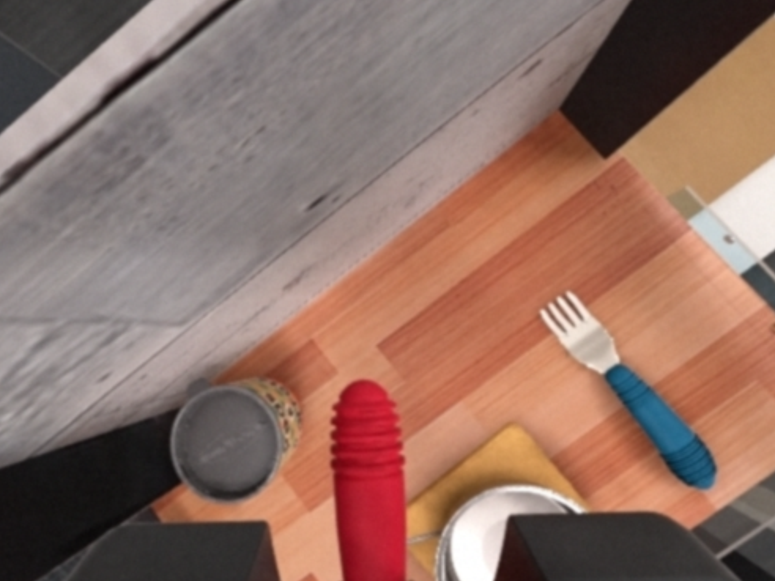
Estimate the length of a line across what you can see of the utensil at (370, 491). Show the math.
Actual size ≈ 2.2 cm
Edges: (334, 492), (404, 491)
Apparent size = √((404 − 334)² + (492 − 491)²) = 70 px
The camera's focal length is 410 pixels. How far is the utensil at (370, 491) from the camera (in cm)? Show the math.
Depth = focal length × actual size / apparent size = 410 × 2.2 / 70 = 12.9 cm
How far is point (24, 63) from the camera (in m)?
0.78
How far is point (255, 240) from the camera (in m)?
0.15
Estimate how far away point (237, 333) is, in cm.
23.6
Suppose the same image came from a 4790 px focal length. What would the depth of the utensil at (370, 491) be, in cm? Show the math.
Depth = focal length × actual size / apparent size = 4790 × 2.2 / 70 = 150.5 cm
